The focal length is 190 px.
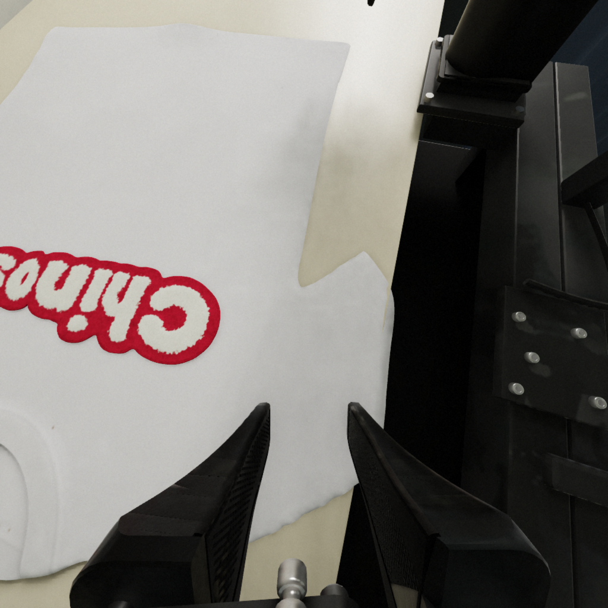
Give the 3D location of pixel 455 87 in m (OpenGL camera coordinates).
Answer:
(0.169, 0.242, -0.215)

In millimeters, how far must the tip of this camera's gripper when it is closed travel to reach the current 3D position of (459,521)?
75

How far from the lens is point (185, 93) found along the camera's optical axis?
0.858 feet

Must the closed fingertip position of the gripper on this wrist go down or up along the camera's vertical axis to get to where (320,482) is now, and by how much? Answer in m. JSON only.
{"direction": "down", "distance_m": 0.069}

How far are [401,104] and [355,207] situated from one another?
170 millimetres

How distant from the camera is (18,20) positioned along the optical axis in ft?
1.078

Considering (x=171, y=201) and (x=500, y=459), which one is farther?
(x=171, y=201)

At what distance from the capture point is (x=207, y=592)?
0.136 ft

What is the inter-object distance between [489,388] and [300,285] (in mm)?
194

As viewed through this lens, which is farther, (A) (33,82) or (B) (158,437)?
(A) (33,82)

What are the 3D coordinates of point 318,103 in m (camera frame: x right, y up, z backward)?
(0.019, 0.260, -0.250)

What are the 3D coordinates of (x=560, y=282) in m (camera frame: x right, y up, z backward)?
(0.235, 0.020, -0.177)

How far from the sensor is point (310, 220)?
0.678 feet

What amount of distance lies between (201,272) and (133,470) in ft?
0.554

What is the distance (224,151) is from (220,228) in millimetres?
109

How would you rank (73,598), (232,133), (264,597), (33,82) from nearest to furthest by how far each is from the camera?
(73,598) → (264,597) → (232,133) → (33,82)

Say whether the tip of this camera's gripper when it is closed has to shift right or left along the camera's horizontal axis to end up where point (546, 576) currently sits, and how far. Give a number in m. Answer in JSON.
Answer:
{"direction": "right", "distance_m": 0.047}

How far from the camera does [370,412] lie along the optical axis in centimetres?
15.7

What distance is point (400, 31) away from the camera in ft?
0.940

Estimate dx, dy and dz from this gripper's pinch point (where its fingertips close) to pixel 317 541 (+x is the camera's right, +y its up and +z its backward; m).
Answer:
(0.007, -0.105, -0.029)

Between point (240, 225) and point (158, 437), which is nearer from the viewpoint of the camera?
point (158, 437)

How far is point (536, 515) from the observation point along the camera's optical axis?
134mm

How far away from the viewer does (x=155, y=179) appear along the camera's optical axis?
0.740 ft

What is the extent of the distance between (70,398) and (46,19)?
632 mm

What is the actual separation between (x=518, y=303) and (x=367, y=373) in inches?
5.58

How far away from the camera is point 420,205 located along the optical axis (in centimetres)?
33.6

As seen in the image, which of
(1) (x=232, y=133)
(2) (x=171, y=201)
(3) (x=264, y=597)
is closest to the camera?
(3) (x=264, y=597)
